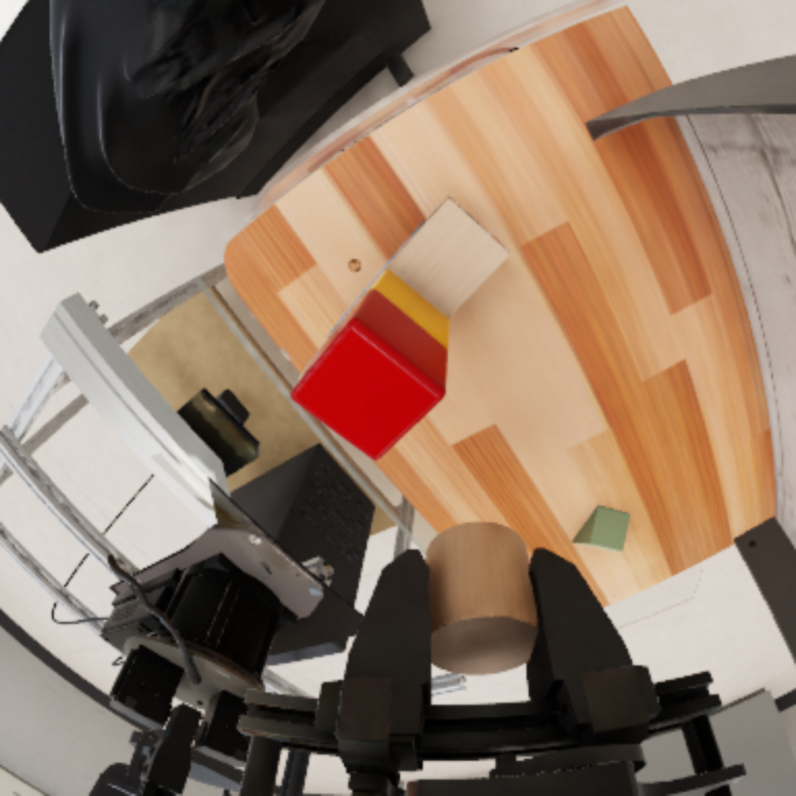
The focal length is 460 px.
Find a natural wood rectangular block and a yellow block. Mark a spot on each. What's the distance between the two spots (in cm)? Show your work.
Natural wood rectangular block: at (465, 260), depth ≈ 15.2 cm
Yellow block: at (411, 303), depth ≈ 14.3 cm
Difference in the image plane ≈ 2.5 cm
Depth difference = 15.2 - 14.3 = 0.9 cm
Distance = √(difference in the image plane² + depth difference²) = √(2.5² + 0.9²) = 2.7 cm
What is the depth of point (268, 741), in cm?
6.8
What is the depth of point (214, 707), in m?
0.238
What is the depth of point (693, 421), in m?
0.263
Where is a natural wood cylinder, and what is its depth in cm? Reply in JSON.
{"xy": [488, 587], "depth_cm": 9.4}
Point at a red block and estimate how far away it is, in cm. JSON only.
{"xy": [370, 396], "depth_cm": 11.1}
